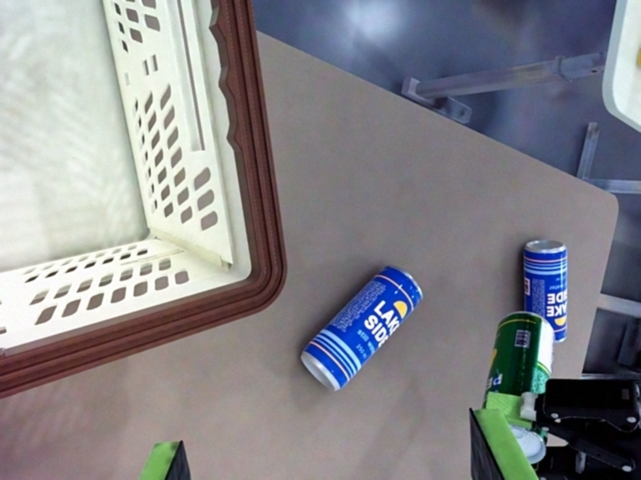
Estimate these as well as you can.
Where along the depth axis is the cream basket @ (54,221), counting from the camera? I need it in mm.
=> It's about 360 mm away.
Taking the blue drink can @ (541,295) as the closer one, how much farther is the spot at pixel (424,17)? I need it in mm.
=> It's 1030 mm deeper.
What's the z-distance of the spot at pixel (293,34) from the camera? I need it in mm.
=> The depth is 1434 mm.
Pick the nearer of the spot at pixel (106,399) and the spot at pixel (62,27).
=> The spot at pixel (62,27) is nearer the lens.
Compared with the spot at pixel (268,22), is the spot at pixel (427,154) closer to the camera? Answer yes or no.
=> yes
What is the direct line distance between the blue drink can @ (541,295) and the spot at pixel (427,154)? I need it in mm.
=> 265 mm
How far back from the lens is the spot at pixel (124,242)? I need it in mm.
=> 388 mm from the camera.
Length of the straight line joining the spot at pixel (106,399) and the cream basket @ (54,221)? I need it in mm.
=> Roughly 151 mm.
